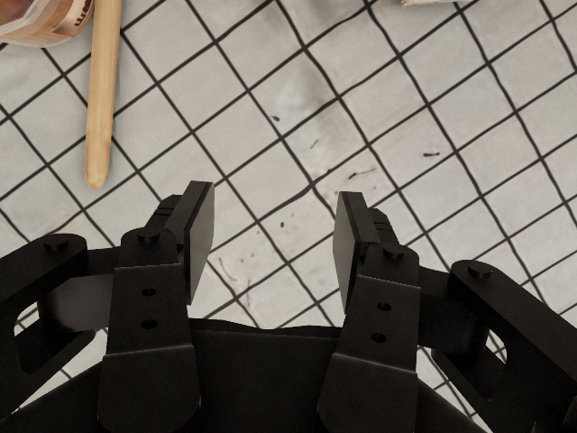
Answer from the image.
which nearer the spot at pixel 49,327 vs the wooden stick located at 97,150: the spot at pixel 49,327
lens-to-spot at pixel 557,277 distance: 366 millimetres
distance from camera to the spot at pixel 350,216: 134 millimetres
depth at the spot at pixel 465,186: 347 millimetres
distance from camera to the spot at pixel 460,302: 107 millimetres
the wooden stick located at 97,150 distance from the spot at pixel 49,327: 232 millimetres
